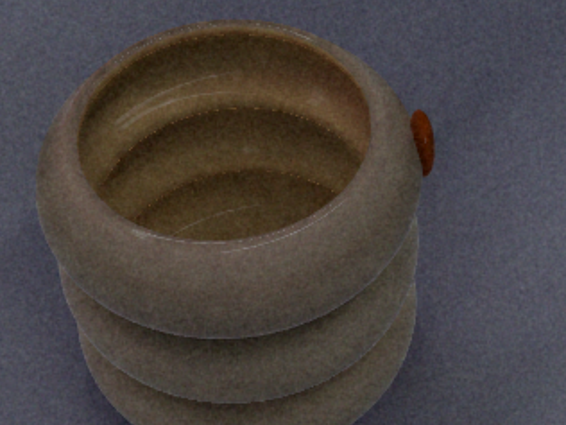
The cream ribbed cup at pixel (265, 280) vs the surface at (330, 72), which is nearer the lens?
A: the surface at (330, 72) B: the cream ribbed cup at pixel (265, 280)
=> B
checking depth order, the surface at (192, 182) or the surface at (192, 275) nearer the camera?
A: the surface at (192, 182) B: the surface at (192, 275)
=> B
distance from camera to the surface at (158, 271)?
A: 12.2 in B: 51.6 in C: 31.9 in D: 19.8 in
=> A
